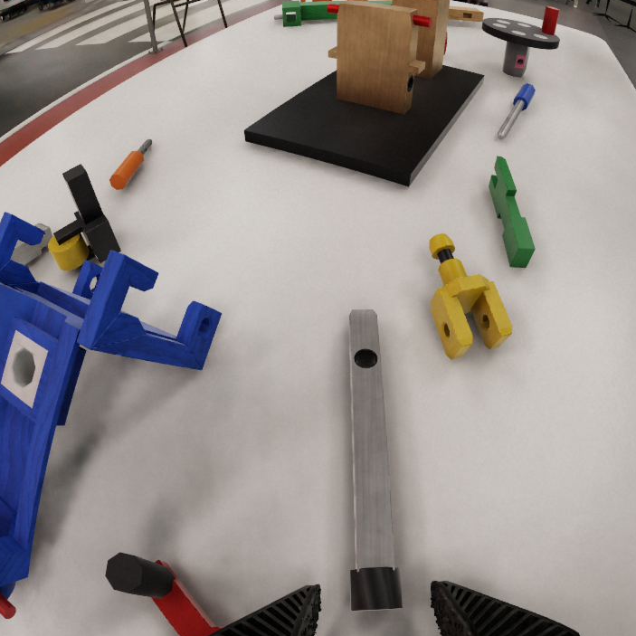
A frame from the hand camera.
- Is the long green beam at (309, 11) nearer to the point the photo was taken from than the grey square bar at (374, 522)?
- no
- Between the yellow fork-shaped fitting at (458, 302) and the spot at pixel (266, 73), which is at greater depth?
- the spot at pixel (266, 73)
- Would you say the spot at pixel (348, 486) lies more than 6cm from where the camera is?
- yes
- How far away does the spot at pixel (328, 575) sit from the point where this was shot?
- 13.5cm
